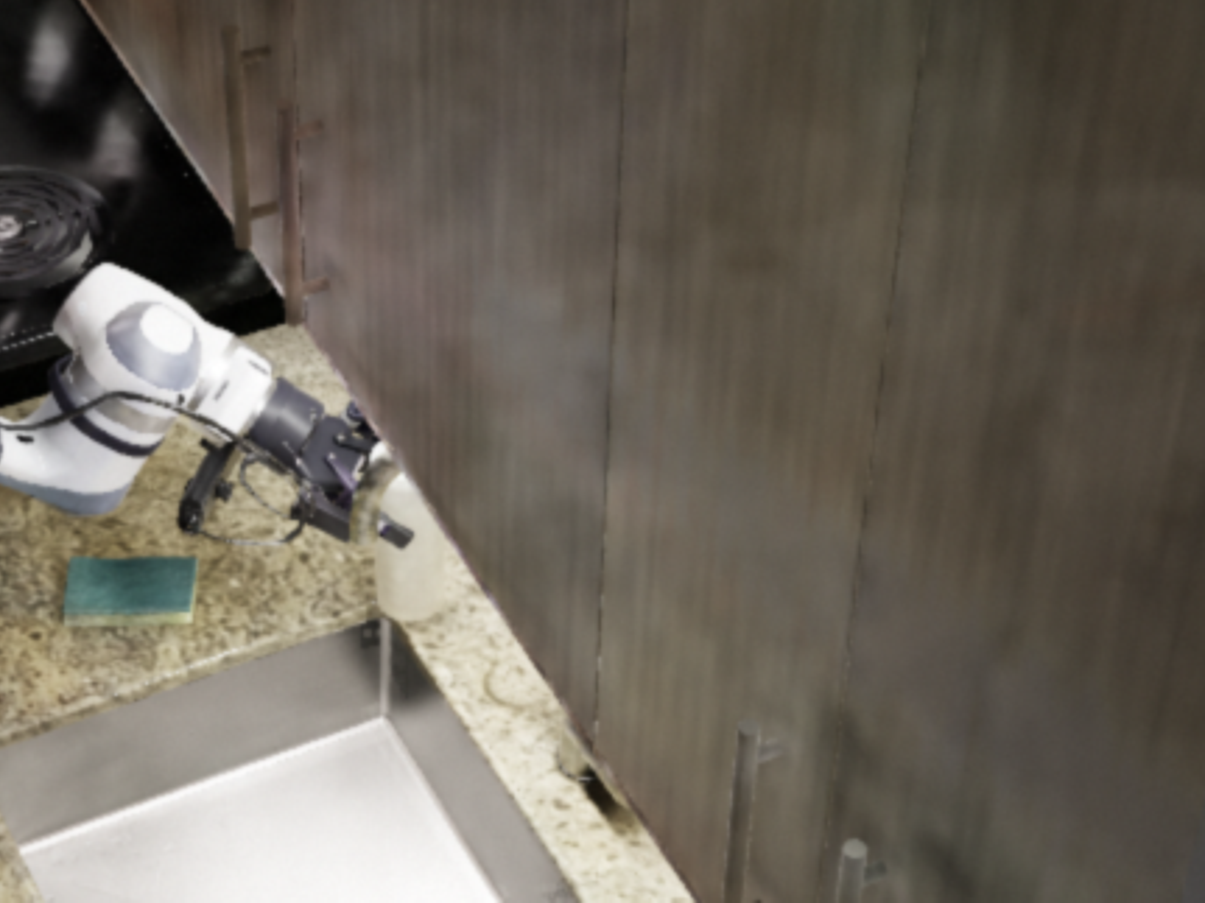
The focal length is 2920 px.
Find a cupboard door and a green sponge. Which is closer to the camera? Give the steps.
Cupboard door: at (761, 403), depth ≈ 140.3 cm
Green sponge: at (90, 594), depth ≈ 261.5 cm
Depths: 140.3 < 261.5
Closer to the camera: cupboard door
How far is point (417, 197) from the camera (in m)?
1.754
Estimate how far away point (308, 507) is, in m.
2.485
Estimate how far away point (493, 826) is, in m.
2.563
